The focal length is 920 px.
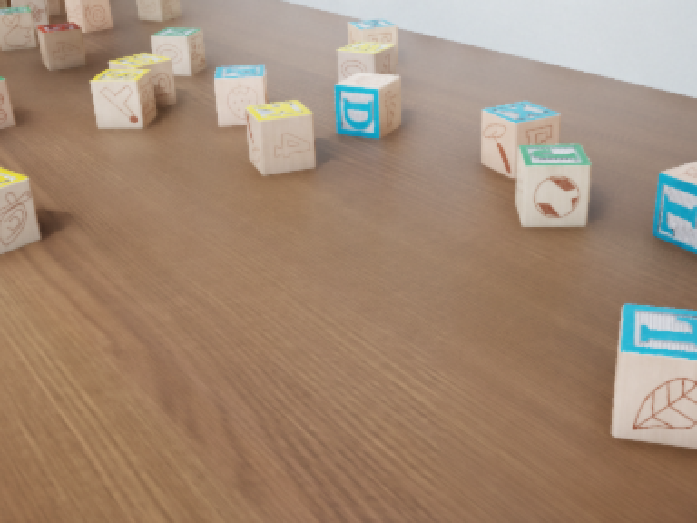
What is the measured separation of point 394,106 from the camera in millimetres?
539

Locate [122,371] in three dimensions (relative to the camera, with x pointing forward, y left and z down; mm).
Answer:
(314, 76, 37)

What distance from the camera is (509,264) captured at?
376mm

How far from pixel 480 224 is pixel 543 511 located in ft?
0.628

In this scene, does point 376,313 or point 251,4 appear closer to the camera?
point 376,313

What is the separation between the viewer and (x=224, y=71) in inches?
22.38

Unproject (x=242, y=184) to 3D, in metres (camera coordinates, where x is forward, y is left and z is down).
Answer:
(0.472, 0.054, -0.039)

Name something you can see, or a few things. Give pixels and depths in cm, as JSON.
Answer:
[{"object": "wooden block", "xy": [131, 106], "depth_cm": 56.1}]

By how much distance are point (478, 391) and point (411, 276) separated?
0.085 meters

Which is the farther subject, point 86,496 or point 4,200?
point 4,200

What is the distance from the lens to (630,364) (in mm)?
256

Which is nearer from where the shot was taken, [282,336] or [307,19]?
[282,336]

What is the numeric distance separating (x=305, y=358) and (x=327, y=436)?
4.6 cm

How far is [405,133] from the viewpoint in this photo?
53.8 centimetres

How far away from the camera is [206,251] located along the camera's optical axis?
39.9cm

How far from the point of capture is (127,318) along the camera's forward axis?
0.347 meters

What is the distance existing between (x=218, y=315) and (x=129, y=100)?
0.843ft

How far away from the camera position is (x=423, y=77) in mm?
655
